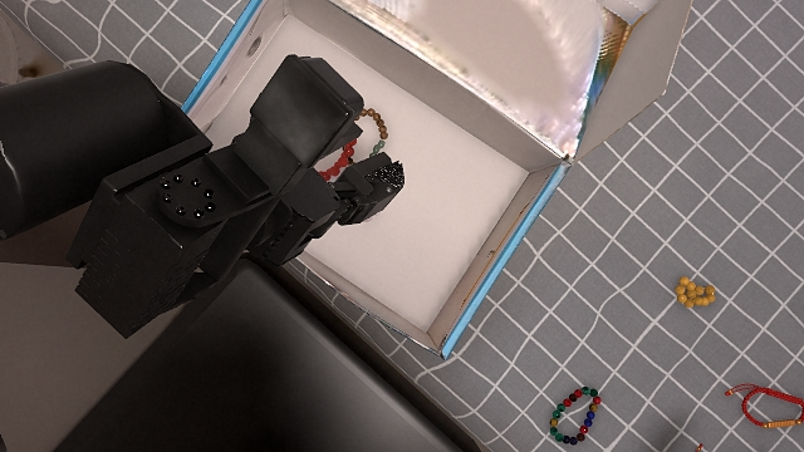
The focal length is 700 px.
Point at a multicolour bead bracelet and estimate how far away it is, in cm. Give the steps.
Location: (588, 391)
Endpoints: (562, 441), (586, 386)
Size in the image = sqrt((586 - 562)^2 + (441 - 386)^2) = 60 px
True size: about 6.9 cm
Distance from the camera = focal length * true size / size in the image = 700 * 6.9 / 60 = 80.5 cm
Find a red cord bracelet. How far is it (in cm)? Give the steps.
Location: (763, 391)
Endpoints: (758, 425), (770, 388)
Size in the image = sqrt((770 - 758)^2 + (425 - 388)^2) = 39 px
True size: about 4.7 cm
Distance from the camera = focal length * true size / size in the image = 700 * 4.7 / 39 = 84.4 cm
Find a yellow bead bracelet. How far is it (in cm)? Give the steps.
Location: (697, 290)
Endpoints: (676, 288), (713, 301)
Size in the image = sqrt((713 - 676)^2 + (301 - 288)^2) = 39 px
True size: about 4.7 cm
Distance from the camera = focal length * true size / size in the image = 700 * 4.7 / 39 = 84.4 cm
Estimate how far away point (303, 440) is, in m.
1.110
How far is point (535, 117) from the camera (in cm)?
72.3
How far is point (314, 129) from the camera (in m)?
0.382
